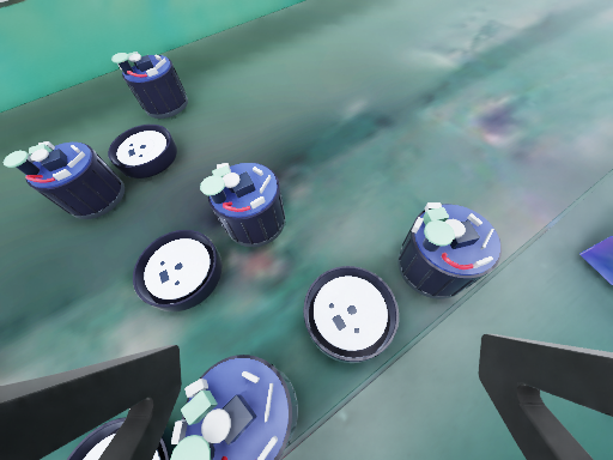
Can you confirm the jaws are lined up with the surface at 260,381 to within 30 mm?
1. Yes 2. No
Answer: 2
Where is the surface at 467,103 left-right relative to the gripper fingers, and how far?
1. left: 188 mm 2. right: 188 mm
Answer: 2
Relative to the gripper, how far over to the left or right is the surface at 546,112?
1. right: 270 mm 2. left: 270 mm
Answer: 1
